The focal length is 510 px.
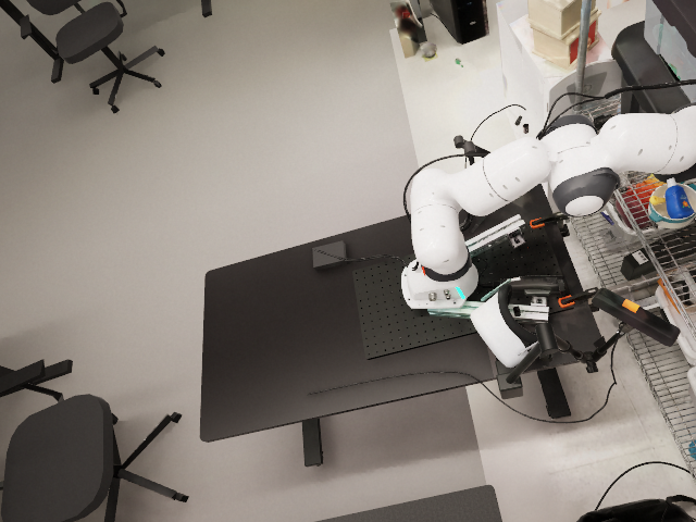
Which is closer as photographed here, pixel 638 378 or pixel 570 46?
pixel 570 46

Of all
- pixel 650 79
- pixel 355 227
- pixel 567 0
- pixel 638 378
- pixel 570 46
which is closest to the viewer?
pixel 650 79

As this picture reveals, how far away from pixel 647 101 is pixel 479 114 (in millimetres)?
1516

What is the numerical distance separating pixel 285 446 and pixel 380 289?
106.7cm

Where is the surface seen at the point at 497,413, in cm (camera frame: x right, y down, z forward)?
(60.7, 62.1, 205.9)

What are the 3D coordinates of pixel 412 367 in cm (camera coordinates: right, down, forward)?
(18.6, 30.4, 146.6)

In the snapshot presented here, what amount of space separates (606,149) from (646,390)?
1380 mm

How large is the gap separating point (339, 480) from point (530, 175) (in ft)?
5.351

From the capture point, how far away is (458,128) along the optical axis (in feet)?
9.197

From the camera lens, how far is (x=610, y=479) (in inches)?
72.03

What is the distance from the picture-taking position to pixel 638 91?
137.0 centimetres

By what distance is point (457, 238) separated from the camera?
1.136 meters

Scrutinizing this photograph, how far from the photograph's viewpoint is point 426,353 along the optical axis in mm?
1470

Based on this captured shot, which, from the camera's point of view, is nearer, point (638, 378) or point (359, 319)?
point (359, 319)

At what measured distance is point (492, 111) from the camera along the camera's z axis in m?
2.785

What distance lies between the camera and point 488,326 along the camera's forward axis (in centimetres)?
129.1

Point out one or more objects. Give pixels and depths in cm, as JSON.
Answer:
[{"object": "cream box", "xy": [568, 46], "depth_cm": 164.3}, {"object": "virtual reality headset", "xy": [494, 311], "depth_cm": 129.8}]

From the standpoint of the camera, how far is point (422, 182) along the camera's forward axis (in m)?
1.193
